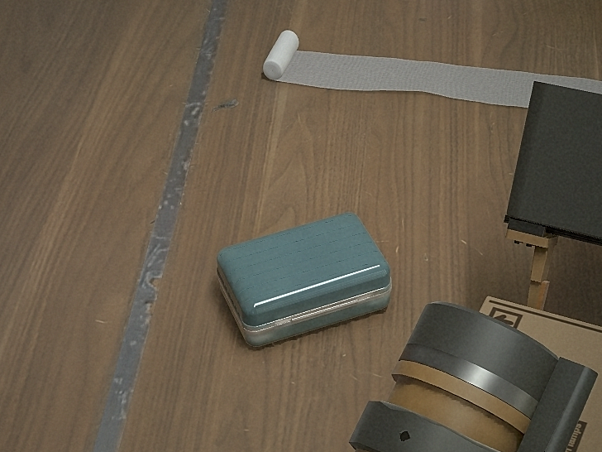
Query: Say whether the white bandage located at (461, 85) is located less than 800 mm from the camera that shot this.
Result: No.
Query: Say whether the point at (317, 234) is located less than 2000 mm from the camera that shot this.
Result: Yes.
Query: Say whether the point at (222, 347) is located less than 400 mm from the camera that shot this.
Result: No.
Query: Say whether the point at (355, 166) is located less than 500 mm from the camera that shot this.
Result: No.
